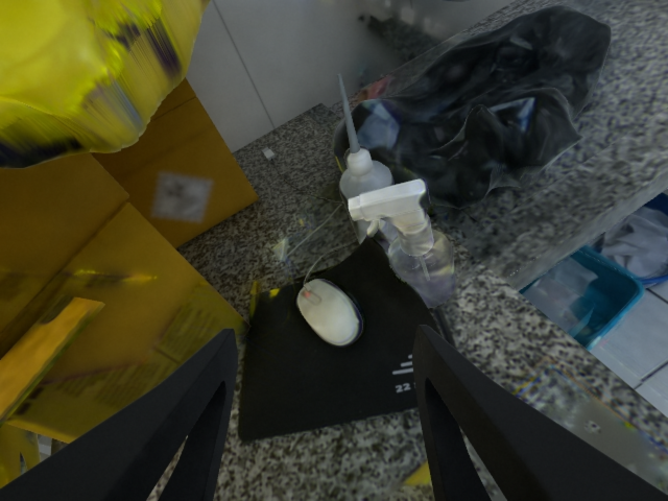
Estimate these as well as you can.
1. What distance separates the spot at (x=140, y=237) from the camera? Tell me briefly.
Depth: 30.8 cm.
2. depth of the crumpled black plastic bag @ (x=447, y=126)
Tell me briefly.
Estimated at 46.2 cm.
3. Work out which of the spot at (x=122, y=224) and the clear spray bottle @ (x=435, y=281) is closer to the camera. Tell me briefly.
the spot at (x=122, y=224)
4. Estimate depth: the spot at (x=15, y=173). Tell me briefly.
Estimated at 23.6 cm.
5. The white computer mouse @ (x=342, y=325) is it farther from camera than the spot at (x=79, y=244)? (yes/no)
yes
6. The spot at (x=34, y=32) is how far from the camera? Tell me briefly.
13.0 cm, roughly.
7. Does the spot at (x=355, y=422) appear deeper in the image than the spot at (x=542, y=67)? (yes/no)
no
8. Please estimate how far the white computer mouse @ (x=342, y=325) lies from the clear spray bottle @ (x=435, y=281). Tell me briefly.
Approximately 10.0 cm.
